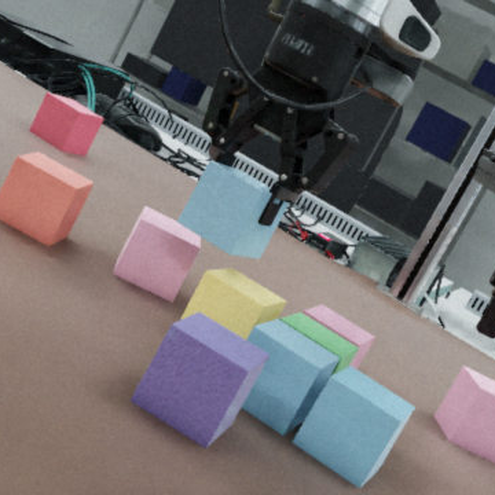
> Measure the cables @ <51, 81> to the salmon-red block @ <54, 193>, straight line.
Just about 0.974 m.
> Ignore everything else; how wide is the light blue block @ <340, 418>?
My estimate is 0.070 m.
